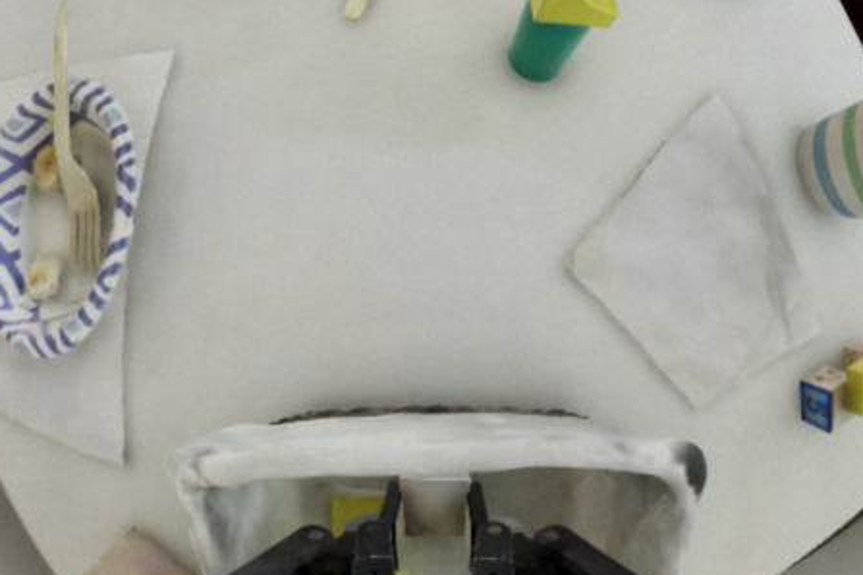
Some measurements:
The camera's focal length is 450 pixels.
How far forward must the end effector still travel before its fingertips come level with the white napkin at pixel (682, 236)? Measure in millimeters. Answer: ~34 millimeters
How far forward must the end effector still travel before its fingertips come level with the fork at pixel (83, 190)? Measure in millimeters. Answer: ~17 millimeters
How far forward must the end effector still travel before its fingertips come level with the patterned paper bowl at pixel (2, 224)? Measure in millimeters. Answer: ~10 millimeters
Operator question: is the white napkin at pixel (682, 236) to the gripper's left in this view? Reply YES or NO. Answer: NO
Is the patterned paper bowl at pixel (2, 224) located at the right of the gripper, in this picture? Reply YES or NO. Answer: NO
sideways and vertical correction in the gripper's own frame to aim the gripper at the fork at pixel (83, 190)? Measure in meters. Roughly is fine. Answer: left 0.19 meters / up 0.15 meters
